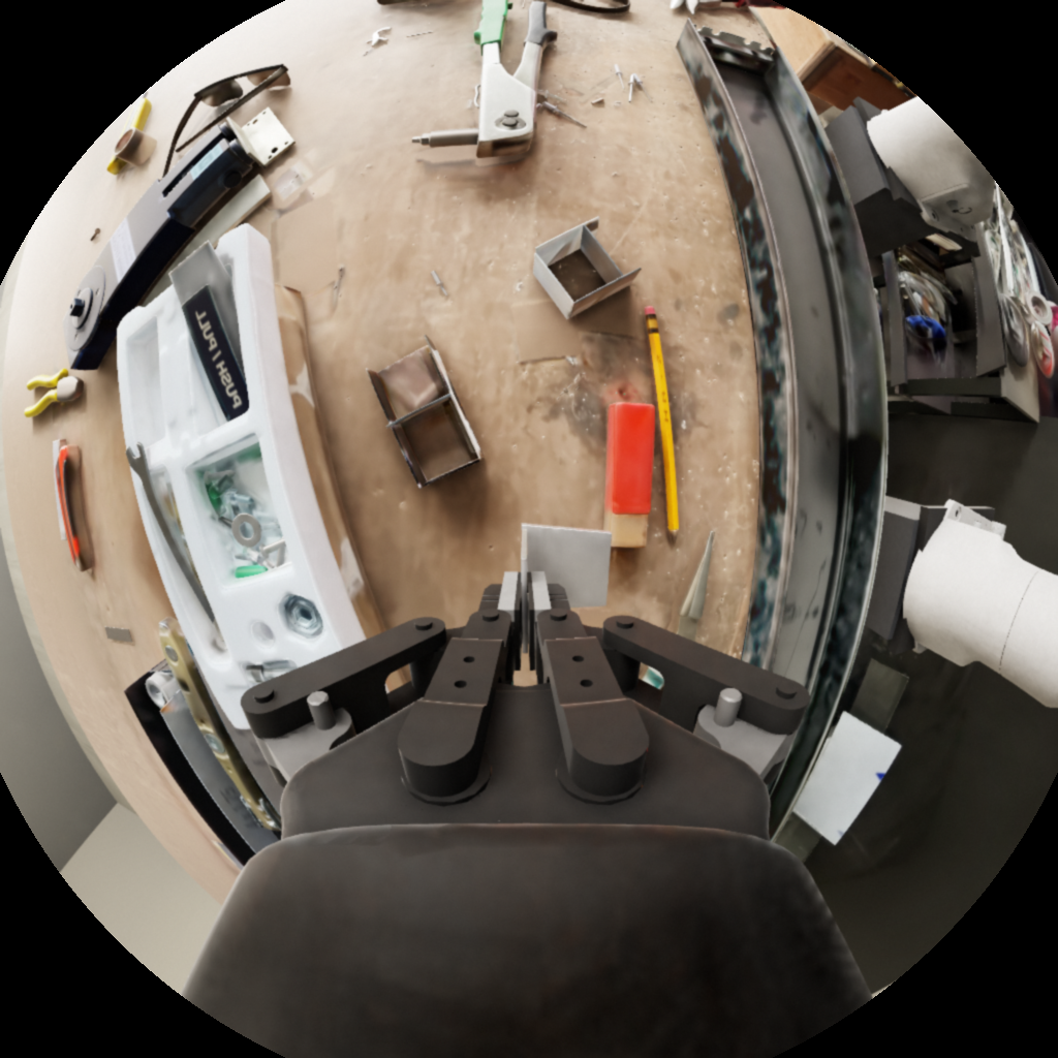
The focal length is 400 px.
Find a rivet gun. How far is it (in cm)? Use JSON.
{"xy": [510, 109], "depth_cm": 17.7}
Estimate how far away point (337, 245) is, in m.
0.228
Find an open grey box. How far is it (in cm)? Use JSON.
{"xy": [578, 236], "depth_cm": 21.5}
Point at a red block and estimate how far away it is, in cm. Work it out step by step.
Position in the image: (639, 455)
Opposite edges: (626, 547), (631, 403)
Apparent span = √((631 - 626)² + (547 - 403)²) = 144 px
Real span ≈ 9.3 cm
Depth = focal length · real span / apparent span = 400 · 9.3 / 144 = 25.8 cm
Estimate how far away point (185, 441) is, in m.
0.176
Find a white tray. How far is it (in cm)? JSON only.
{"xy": [174, 433], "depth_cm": 17.4}
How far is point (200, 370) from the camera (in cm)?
17.6
